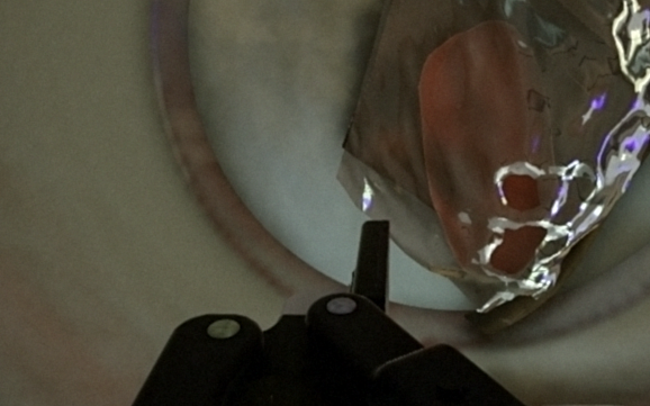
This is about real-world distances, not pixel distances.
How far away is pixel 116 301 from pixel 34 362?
0.034 meters

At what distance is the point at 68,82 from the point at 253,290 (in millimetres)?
96

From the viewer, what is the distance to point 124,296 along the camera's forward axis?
0.572 ft

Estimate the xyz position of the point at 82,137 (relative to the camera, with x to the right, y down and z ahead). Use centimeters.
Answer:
(-5.6, -1.5, 17.0)

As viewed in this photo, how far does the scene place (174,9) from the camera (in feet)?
0.692

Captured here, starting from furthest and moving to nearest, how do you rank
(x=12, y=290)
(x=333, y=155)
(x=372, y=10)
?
(x=333, y=155), (x=372, y=10), (x=12, y=290)

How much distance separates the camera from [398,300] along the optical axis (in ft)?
0.828

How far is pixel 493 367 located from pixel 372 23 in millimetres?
124

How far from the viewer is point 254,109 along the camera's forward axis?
226 mm

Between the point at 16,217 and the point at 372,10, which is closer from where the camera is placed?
the point at 16,217

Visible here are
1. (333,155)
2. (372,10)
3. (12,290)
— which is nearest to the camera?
(12,290)

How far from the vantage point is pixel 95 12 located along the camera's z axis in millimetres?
169

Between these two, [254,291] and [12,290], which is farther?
[254,291]

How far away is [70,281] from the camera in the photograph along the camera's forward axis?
156 millimetres

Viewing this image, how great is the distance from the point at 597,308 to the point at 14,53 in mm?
199

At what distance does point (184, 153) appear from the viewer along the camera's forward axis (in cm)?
22.7

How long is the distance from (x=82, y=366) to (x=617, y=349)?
0.544ft

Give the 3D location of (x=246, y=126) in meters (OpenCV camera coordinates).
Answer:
(-0.025, -0.025, 0.228)

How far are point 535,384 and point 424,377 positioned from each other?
0.497 ft

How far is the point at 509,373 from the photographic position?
0.766 feet

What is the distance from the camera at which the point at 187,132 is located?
0.226m

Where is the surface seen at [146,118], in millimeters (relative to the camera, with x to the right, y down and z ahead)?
(-52, -25, 212)
